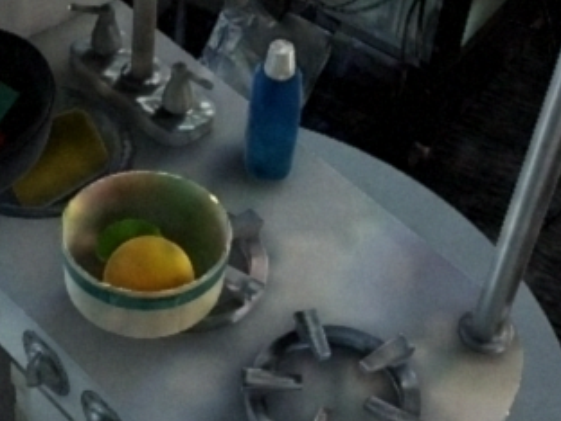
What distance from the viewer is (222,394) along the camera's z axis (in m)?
0.967

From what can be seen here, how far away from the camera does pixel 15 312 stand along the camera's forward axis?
1.017 metres

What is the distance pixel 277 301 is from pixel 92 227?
0.156m

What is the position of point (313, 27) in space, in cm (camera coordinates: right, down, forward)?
(7.2, -38.9, 280.3)

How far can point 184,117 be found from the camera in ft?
3.780

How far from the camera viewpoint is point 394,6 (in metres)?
2.751

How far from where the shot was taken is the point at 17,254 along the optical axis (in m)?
1.044

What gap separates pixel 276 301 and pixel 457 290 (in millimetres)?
151

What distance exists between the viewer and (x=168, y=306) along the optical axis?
36.32 inches

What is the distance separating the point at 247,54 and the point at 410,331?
6.163 ft

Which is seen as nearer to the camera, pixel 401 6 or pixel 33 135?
pixel 33 135

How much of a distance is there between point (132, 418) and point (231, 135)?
0.316 meters

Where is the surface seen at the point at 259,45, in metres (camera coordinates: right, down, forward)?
(-0.044, -0.353, 2.824)

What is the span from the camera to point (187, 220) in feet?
3.351

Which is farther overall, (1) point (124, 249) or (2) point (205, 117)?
(2) point (205, 117)

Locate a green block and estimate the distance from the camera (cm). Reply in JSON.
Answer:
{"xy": [6, 121], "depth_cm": 108.7}

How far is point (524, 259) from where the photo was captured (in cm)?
95.5
